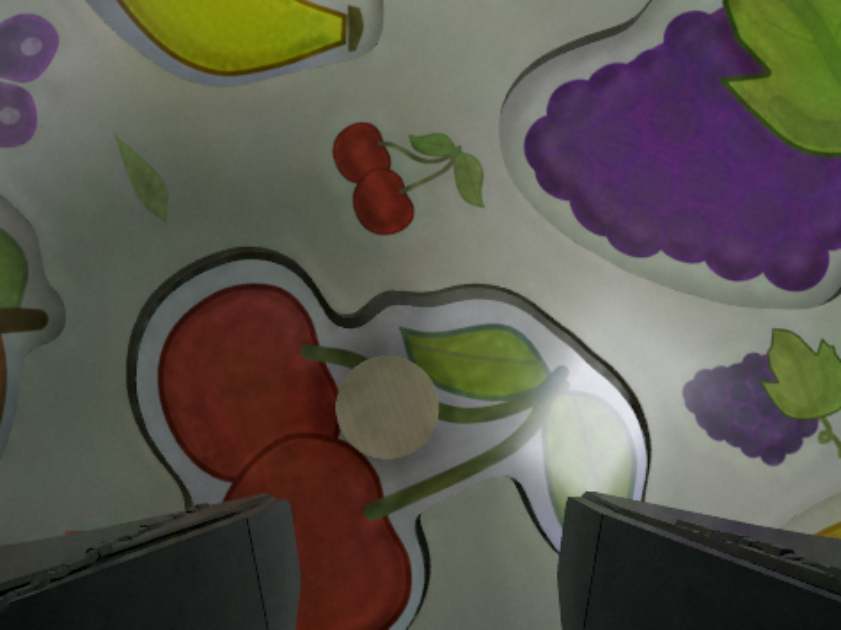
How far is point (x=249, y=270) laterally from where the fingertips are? 2.5 cm left
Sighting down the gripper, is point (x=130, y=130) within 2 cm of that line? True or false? False
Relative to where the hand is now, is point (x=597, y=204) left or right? Right
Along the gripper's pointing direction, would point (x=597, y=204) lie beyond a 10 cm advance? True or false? False
